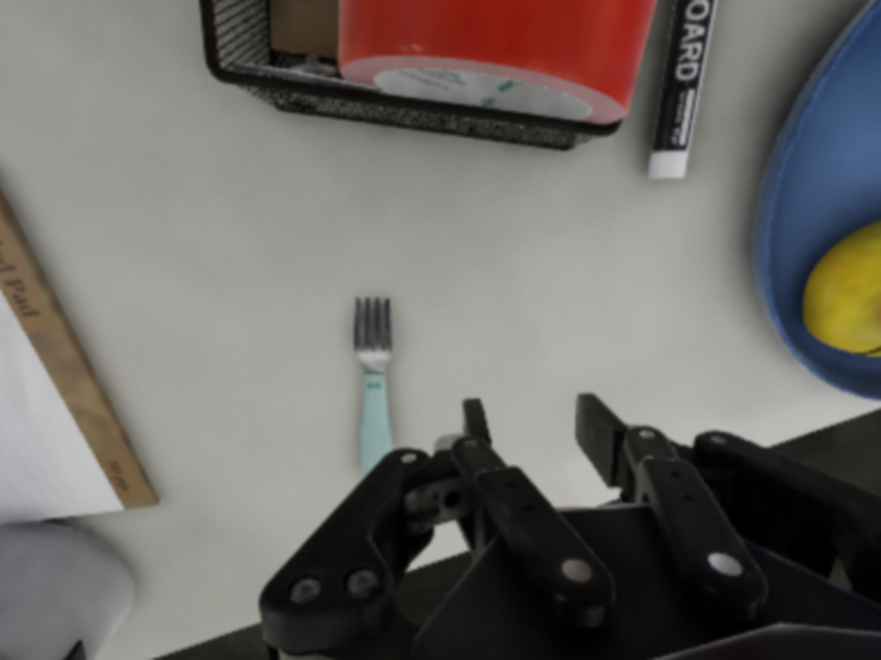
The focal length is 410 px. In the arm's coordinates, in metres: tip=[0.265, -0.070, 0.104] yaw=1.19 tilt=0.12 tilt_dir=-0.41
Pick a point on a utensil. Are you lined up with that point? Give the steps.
Utensil: pixel (377, 430)
Going straight down, the gripper lands at: (499, 342)
Error right in the image: about -0.079 m
Error up in the image: about -0.053 m
Image right, in the arm's axes = (cos(yaw), sin(yaw)) = (cos(1.19), sin(1.19)) = (0.372, 0.928)
Image up, in the arm's axes = (-sin(yaw), cos(yaw)) = (-0.928, 0.372)
Move = error right * image right + error up * image up = -0.079 * (0.372, 0.928) + (-0.053) * (-0.928, 0.372) = (0.020, -0.093) m
Goal = tip + move = (0.265, -0.070) + (0.020, -0.093) = (0.285, -0.163) m
Distance to move = sqrt(0.020^2 + (-0.093)^2) = 0.095 m
Lined up (within 0.02 m)? 0.095 >= 0.02, so no
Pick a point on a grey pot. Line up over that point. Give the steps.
Grey pot: pixel (27, 576)
Going straight down, the gripper lands at: (499, 342)
Error right in the image: about -0.298 m
Error up in the image: about -0.126 m
Image right, in the arm's axes = (cos(yaw), sin(yaw)) = (cos(1.19), sin(1.19)) = (0.372, 0.928)
Image up, in the arm's axes = (-sin(yaw), cos(yaw)) = (-0.928, 0.372)
Move = error right * image right + error up * image up = -0.298 * (0.372, 0.928) + (-0.126) * (-0.928, 0.372) = (0.006, -0.323) m
Goal = tip + move = (0.265, -0.070) + (0.006, -0.323) = (0.271, -0.393) m
Distance to move = sqrt(0.006^2 + (-0.323)^2) = 0.323 m
Lined up already (within 0.02 m)? 0.323 >= 0.02, so no
